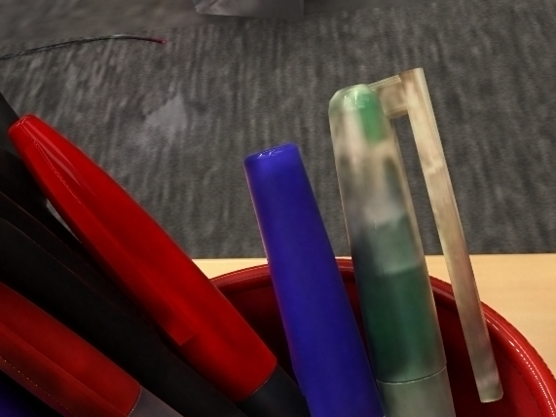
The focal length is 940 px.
nearer the camera, the surface at x=80, y=173 or the surface at x=516, y=140: surface at x=80, y=173
nearer item, the surface at x=464, y=168 vs the surface at x=276, y=355: surface at x=276, y=355
the surface at x=244, y=337 depth estimate (millimetres): 158
the surface at x=244, y=266 depth estimate (millimetres): 295
3D dist the surface at x=176, y=303 to the surface at x=516, y=140 (millimetres): 1775
measured depth of the surface at x=176, y=303 (millimetres): 153
